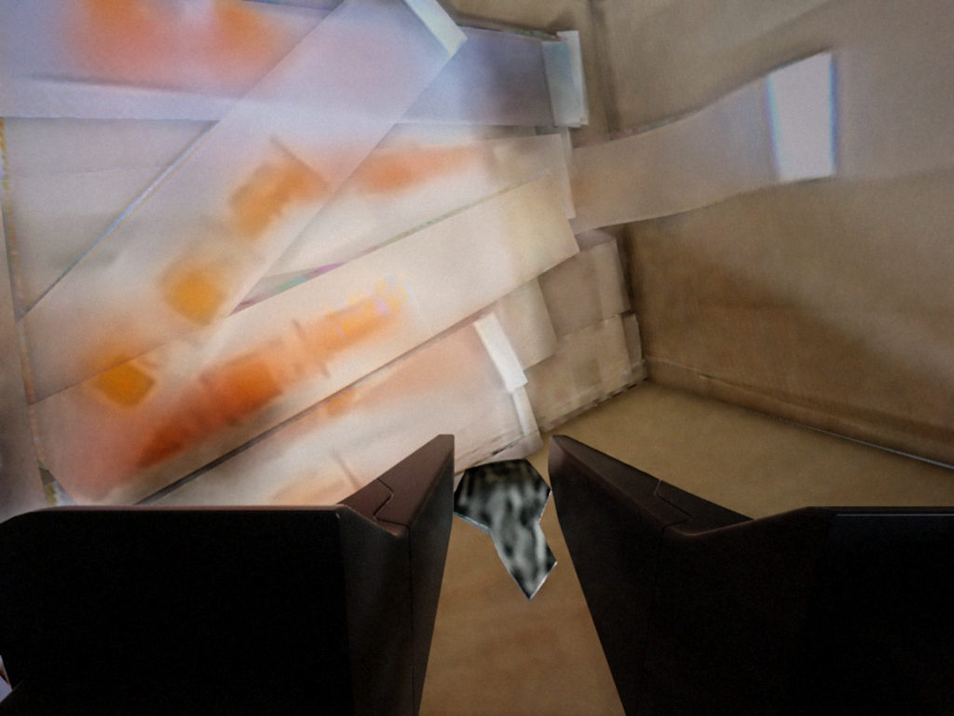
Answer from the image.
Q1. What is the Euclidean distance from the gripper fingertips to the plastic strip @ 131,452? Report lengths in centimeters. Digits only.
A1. 13.5

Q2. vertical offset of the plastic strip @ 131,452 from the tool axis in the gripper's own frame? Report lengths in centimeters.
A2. 1.9 down

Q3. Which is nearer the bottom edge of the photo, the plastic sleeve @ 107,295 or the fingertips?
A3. the fingertips

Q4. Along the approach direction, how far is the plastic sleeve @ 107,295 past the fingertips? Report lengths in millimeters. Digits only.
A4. 52

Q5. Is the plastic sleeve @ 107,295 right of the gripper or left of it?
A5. left

